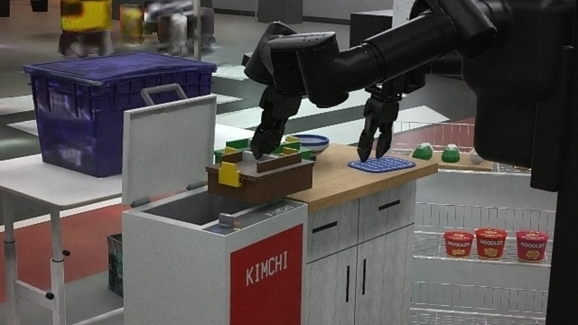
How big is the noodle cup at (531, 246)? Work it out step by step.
Physical span ≈ 8.4 cm
Opposite edges: (516, 246), (546, 246)
Span in the image = 546 − 516 = 30 px
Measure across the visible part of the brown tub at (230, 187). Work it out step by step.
Physical span ≈ 24.2 cm
Opposite edges: (207, 181), (312, 185)
Span in the image = √((312 − 207)² + (185 − 181)²) = 105 px
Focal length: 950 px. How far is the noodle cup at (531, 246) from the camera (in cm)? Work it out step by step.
Distance = focal length × physical span ÷ span in the image = 950 × 8.4 ÷ 30 = 266.0 cm
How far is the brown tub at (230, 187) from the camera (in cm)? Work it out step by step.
Distance = focal length × physical span ÷ span in the image = 950 × 24.2 ÷ 105 = 219.0 cm
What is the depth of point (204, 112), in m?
2.243
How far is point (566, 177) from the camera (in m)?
1.898
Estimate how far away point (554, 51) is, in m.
1.840
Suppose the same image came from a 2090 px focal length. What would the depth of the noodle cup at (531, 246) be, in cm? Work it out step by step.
Distance = focal length × physical span ÷ span in the image = 2090 × 8.4 ÷ 30 = 585.2 cm
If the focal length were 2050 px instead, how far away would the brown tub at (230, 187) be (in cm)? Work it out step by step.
Distance = focal length × physical span ÷ span in the image = 2050 × 24.2 ÷ 105 = 472.5 cm
